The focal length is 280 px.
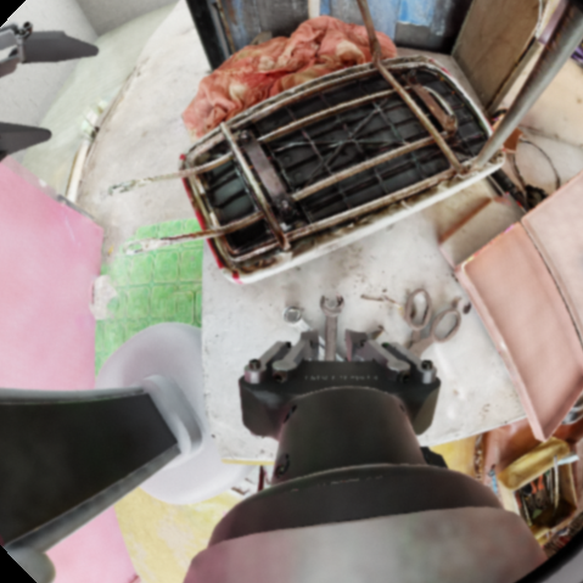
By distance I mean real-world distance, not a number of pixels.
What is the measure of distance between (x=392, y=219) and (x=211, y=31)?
0.51 m

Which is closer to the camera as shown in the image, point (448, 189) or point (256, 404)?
point (256, 404)

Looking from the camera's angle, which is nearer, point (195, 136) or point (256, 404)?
point (256, 404)

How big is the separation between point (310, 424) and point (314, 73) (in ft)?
1.11

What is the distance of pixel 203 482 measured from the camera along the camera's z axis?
64.2 centimetres

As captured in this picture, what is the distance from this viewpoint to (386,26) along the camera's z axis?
367 millimetres

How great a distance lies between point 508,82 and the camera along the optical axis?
222 mm

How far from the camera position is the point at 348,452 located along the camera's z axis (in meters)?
0.06

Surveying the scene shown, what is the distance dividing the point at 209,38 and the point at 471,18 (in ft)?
1.57

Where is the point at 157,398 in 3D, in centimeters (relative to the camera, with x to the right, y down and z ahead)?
(-34.5, 27.3, 62.1)

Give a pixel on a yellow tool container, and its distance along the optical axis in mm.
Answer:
(532, 467), 363 mm

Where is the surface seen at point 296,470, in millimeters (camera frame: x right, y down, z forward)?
(1, 43, 58)

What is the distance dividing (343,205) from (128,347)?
30.88 inches

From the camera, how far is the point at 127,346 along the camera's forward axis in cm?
74.7

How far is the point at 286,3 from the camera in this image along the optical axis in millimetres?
334

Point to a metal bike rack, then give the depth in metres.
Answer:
(317, 152), 0.238 metres

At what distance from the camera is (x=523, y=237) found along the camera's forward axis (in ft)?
0.79

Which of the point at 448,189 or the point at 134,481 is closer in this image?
the point at 448,189

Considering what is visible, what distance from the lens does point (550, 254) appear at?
8.96 inches
